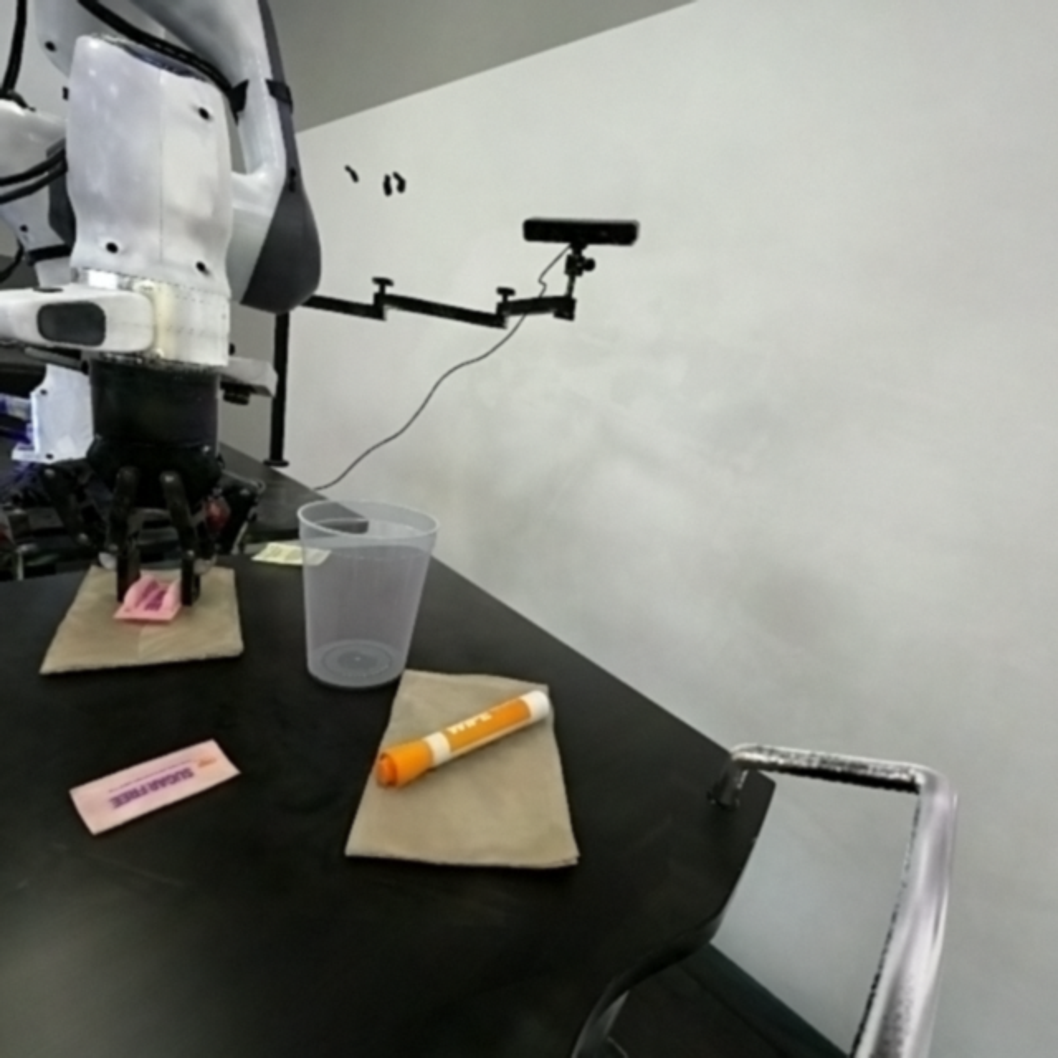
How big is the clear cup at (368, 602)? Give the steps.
Physical size ≈ 13.6 cm
Edge pixels: (368, 501), (368, 689)
Size in pixels = 689 − 501 = 188 px
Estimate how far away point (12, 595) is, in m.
0.416
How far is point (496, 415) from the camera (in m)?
1.453
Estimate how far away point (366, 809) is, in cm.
26.8
